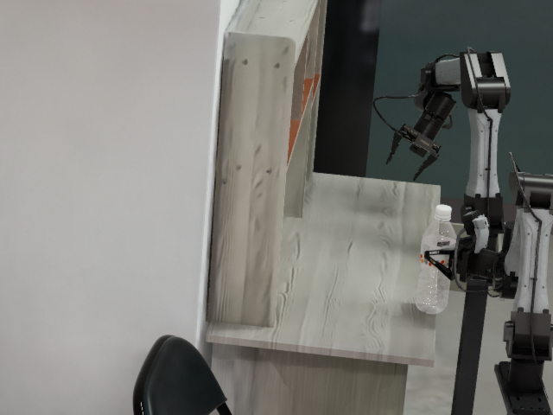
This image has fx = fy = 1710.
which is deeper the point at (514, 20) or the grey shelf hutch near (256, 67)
The point at (514, 20)
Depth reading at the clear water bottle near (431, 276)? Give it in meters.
Around 3.53 m
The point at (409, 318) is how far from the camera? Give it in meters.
Around 3.53 m
